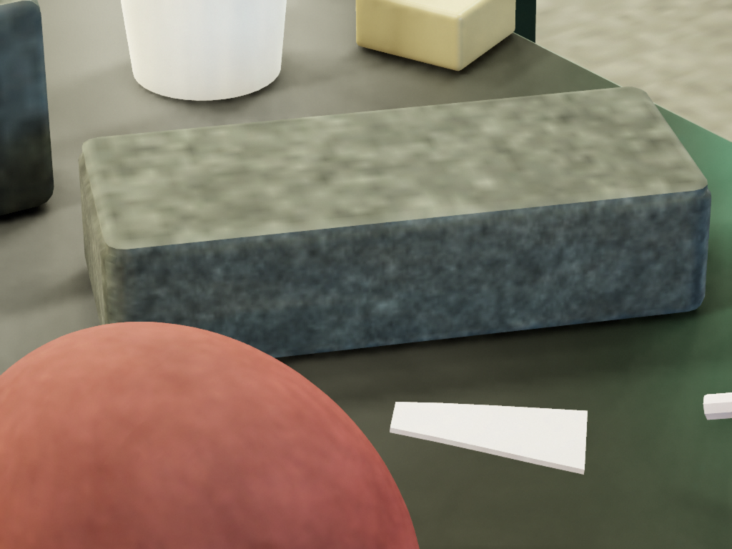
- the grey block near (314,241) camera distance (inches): 20.7
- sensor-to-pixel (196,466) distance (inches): 14.3
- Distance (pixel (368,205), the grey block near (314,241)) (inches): 0.6
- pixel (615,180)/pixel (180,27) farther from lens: pixel (180,27)
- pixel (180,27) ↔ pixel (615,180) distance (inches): 5.6
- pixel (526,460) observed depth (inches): 15.2
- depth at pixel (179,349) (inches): 14.9
